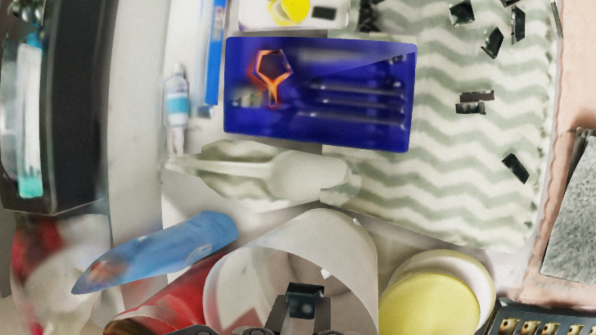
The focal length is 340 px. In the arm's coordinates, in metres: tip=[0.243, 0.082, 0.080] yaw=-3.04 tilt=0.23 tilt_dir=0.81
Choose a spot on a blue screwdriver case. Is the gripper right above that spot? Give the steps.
Blue screwdriver case: pixel (290, 106)
Where the gripper would land: (335, 248)
Offset right in the picture: about -0.031 m
Offset up in the picture: about 0.096 m
Picture right, in the arm's axes = (cos(yaw), sin(yaw)) = (cos(-3.04), sin(-3.04)) = (-0.995, -0.101)
Picture up, in the arm's axes = (-sin(yaw), cos(yaw)) = (0.101, -0.995)
Move = offset right * picture right + offset up * picture up = -0.031 * (-0.995, -0.101) + 0.096 * (0.101, -0.995) = (0.041, -0.092) m
Goal = tip + move = (0.243, 0.082) + (0.041, -0.092) = (0.284, -0.010) m
Length of the move = sqrt(0.041^2 + (-0.092)^2) = 0.101 m
Lined up (within 0.02 m)? 0.101 >= 0.02, so no
